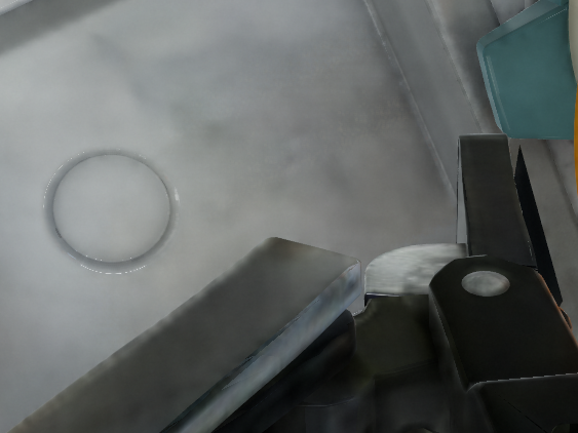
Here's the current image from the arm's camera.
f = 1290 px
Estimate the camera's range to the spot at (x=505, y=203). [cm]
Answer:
The spot at (x=505, y=203) sits about 14.3 cm away.
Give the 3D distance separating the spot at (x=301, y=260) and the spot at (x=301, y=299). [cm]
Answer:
~0.7 cm
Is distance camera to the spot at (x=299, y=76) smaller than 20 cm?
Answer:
No.
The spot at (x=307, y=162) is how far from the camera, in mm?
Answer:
Looks like 412 mm.
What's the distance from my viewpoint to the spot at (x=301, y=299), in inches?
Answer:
I'd say 4.4 in.
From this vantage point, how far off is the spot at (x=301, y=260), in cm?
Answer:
Roughly 11.7 cm from the viewpoint.
